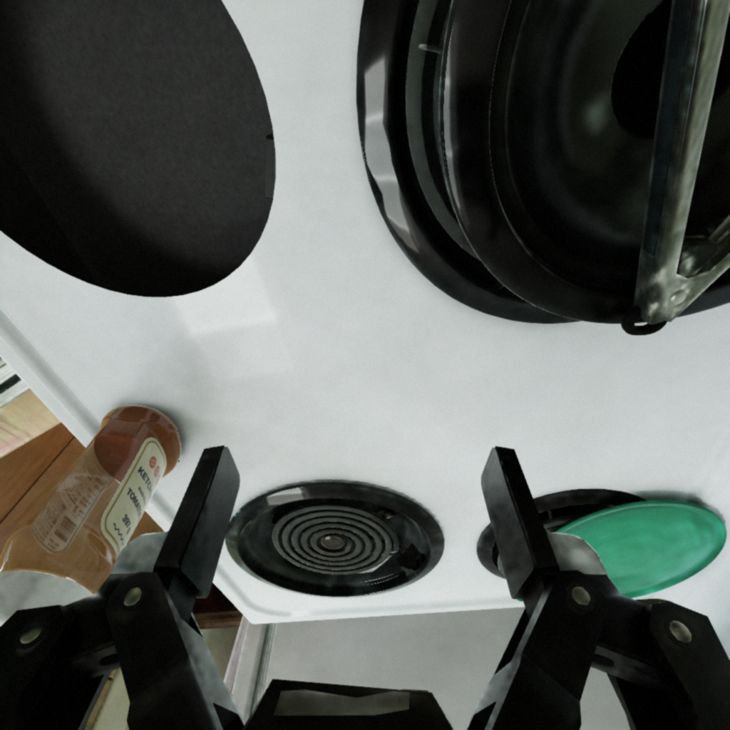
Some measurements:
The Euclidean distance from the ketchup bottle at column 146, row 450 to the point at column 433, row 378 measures 22.3 cm.
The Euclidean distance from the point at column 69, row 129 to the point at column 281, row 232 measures 15.9 cm.
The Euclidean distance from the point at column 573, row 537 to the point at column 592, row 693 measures 73.3 cm.
